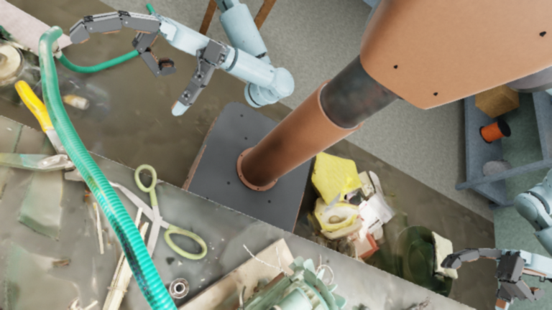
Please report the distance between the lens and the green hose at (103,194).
0.434 m
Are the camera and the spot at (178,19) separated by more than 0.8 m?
Yes
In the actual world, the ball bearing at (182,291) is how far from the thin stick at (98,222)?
0.191 m
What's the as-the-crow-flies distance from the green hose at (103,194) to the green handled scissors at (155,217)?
0.159 m
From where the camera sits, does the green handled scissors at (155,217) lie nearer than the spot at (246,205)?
Yes
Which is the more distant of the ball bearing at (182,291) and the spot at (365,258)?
The spot at (365,258)
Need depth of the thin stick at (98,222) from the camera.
0.540 m
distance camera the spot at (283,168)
1.076 m
